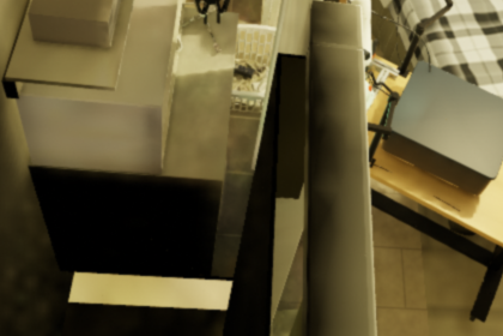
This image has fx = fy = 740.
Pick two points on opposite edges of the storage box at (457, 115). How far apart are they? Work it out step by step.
Real size: about 45.1 cm
Edges: (430, 173), (473, 84)
Size in the image = sqrt((473 - 430)^2 + (173 - 84)^2) = 99 px
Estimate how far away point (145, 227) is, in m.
2.744
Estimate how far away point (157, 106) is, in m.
2.154
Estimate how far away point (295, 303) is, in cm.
351.4
